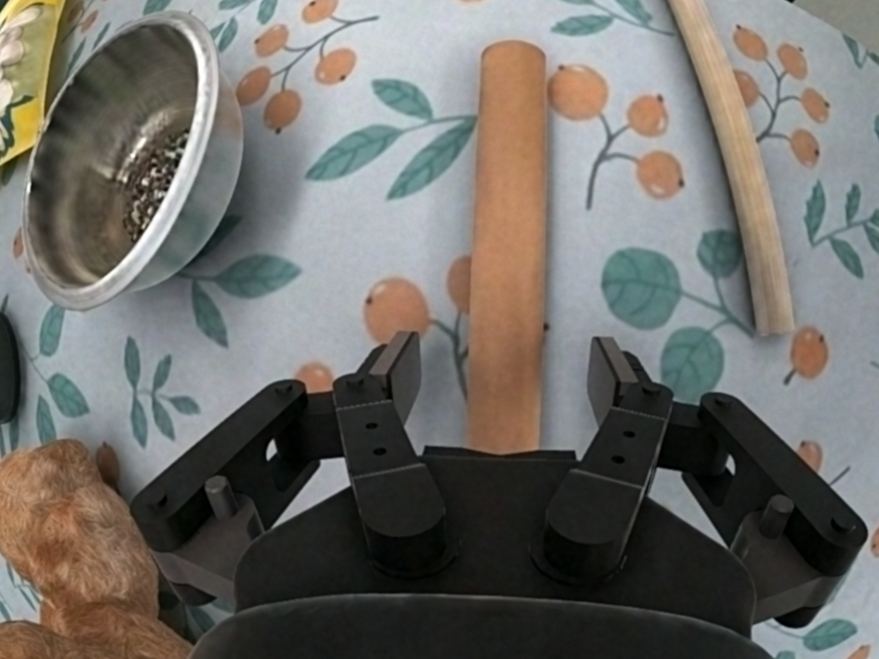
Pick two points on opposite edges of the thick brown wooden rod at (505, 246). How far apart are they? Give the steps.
Actual span ≈ 2.6 cm
Edge pixels: (471, 246), (545, 248)
Span in pixels = √((545 - 471)² + (248 - 246)²) = 74 px
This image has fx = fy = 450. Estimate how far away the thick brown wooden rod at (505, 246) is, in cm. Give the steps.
Depth = focal length · actual span / span in pixels = 450 · 2.6 / 74 = 15.8 cm
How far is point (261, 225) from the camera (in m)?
0.18
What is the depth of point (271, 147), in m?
0.18
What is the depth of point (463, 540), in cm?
6.5
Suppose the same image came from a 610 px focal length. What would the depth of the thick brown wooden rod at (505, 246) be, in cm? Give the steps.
Depth = focal length · actual span / span in pixels = 610 · 2.6 / 74 = 21.4 cm
